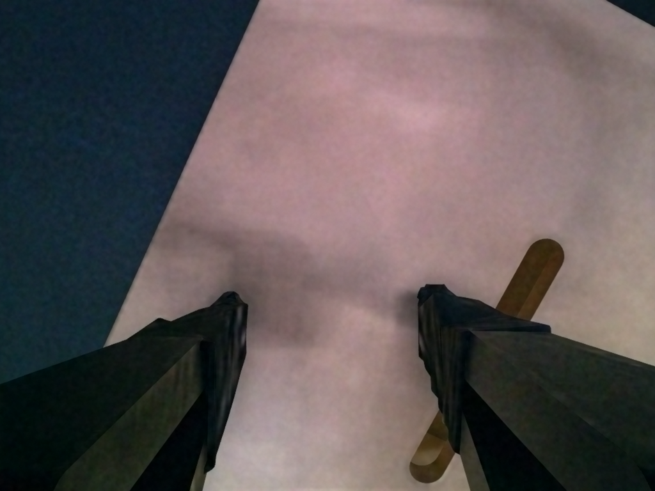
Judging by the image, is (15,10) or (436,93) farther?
(15,10)

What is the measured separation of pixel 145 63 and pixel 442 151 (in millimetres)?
143

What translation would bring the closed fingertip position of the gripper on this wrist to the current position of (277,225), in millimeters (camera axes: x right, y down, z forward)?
(-11, -16, 7)

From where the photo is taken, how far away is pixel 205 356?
0.373 feet

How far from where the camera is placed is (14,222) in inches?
9.89

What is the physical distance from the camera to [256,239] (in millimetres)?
139

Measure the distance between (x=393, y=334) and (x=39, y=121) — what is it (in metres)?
0.167

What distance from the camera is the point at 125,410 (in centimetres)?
7.2

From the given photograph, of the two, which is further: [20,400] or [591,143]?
[591,143]

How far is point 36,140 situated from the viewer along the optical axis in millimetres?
245

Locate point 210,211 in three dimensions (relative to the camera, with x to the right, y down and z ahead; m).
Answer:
(-0.024, -0.007, 0.138)

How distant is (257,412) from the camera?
14.7cm

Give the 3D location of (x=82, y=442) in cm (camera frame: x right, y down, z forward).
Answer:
(-2.3, 1.8, 6.4)

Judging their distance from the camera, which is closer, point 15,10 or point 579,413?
point 579,413

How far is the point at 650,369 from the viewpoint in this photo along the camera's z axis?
0.271 feet

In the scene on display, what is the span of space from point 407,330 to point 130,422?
3.15 inches

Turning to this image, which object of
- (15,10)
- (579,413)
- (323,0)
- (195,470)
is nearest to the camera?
(579,413)

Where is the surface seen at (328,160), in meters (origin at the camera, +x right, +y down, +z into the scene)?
(0.000, -0.017, 0.136)

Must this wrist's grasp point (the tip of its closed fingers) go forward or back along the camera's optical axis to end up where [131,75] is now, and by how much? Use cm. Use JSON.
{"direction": "forward", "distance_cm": 10.9}

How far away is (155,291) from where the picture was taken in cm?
14.2

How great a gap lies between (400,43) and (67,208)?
0.164m

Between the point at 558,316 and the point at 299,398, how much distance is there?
5.7 centimetres

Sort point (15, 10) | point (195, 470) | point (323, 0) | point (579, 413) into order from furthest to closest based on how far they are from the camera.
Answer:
point (15, 10) > point (323, 0) > point (195, 470) > point (579, 413)

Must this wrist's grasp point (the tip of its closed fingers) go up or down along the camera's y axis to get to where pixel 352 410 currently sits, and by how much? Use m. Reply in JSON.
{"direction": "down", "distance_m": 0.024}

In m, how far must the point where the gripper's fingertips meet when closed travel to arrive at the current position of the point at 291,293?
0.013

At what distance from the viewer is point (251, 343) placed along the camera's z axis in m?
0.144

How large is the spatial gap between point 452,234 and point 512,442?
0.048m
